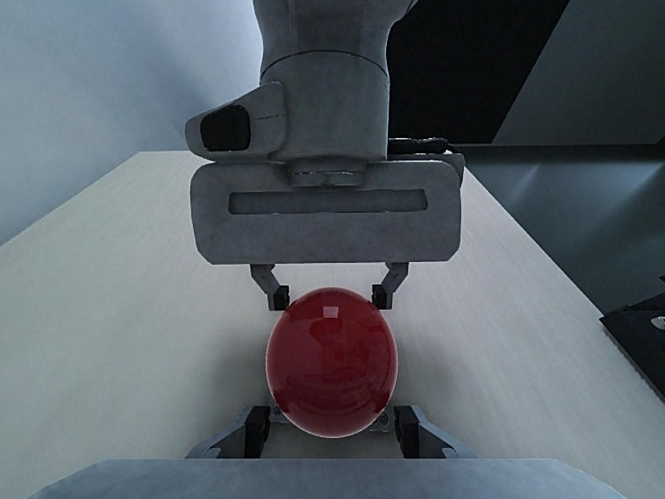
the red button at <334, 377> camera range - 106 millimetres
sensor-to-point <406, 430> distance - 111 millimetres
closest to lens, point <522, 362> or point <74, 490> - point <74, 490>
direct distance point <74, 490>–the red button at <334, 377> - 96 millimetres
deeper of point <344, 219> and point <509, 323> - point <509, 323>
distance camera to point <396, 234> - 147 millimetres
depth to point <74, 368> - 174 millimetres
